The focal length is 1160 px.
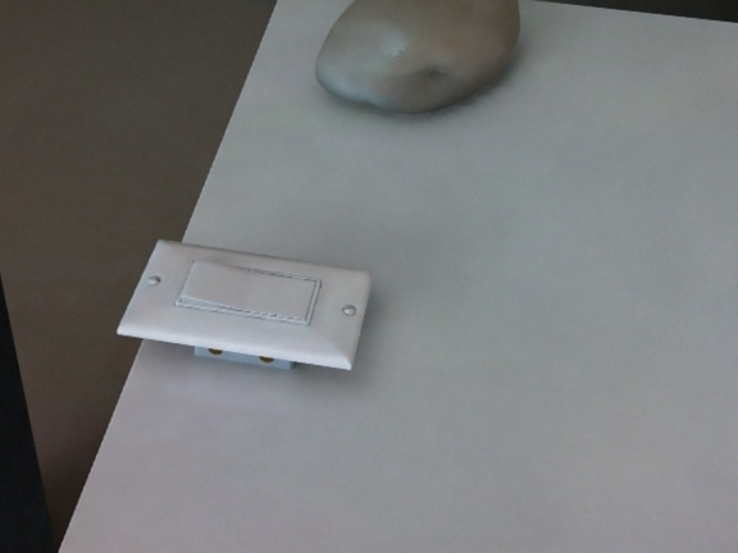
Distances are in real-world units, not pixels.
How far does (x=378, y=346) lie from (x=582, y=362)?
0.106 meters

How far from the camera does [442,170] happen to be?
722mm

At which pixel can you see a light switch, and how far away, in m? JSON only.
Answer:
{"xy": [229, 324], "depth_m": 0.562}

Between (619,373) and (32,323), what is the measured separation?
1.229 m

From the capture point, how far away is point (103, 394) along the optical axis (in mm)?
1571

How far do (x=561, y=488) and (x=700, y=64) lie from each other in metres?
0.414

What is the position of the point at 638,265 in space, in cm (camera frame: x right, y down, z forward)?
(15.4, -0.6, 66.4)

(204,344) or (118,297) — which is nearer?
(204,344)

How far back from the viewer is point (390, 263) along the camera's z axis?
0.654m

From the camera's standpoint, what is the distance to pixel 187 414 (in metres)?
0.562

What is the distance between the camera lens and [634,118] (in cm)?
77.8

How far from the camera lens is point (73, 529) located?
0.508 meters

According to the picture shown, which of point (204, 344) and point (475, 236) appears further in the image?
point (475, 236)

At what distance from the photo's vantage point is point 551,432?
566mm

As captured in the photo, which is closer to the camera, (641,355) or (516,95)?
(641,355)

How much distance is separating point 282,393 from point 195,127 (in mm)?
1533

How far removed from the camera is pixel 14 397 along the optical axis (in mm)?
1139

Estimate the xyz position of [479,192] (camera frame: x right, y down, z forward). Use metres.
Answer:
(0.067, -0.051, 0.707)
